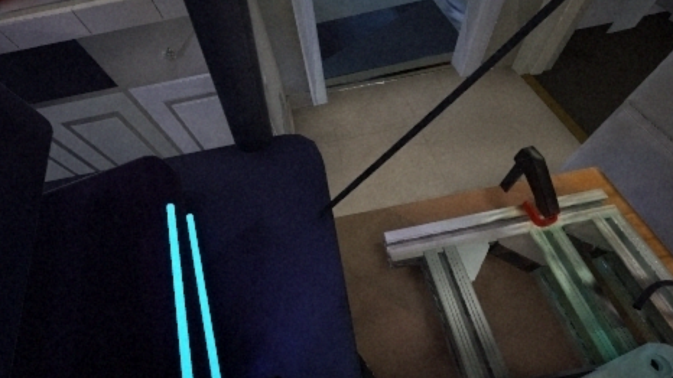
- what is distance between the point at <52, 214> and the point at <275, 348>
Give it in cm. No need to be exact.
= 14
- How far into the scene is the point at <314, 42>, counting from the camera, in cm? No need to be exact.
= 136
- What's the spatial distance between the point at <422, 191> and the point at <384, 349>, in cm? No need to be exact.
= 108
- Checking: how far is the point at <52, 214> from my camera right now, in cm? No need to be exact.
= 15
